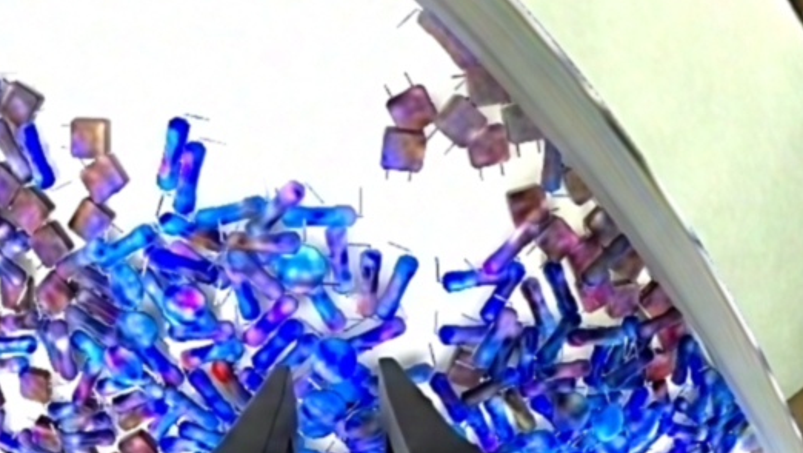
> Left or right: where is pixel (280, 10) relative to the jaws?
Left
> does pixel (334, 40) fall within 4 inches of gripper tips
Yes
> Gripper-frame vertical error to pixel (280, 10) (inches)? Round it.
Up by 3 inches
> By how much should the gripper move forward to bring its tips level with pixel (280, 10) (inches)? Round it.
2 inches
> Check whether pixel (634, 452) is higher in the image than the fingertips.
No
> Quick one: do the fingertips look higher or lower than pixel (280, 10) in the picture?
Lower
